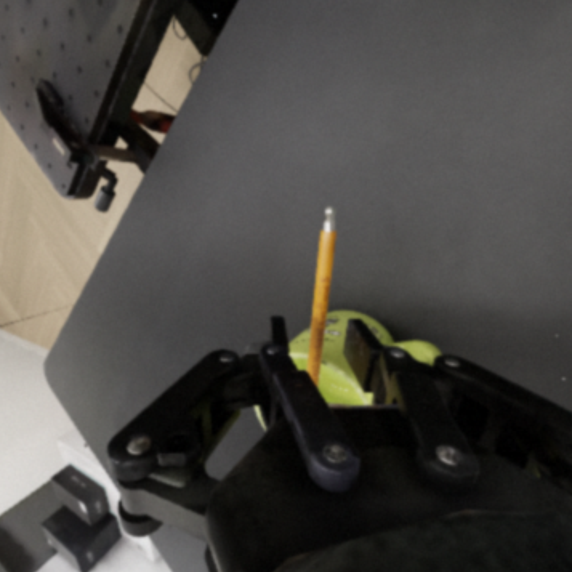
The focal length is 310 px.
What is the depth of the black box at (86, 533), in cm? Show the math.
Actual size ≈ 21.6 cm
Edge pixels: (60, 508), (105, 552)
Apparent size = sqrt((105 - 60)^2 + (552 - 508)^2) = 63 px
Depth = focal length * actual size / apparent size = 310 * 21.6 / 63 = 106.3 cm
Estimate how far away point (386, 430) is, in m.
0.087
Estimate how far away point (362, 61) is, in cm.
21.0
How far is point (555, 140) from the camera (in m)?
0.176
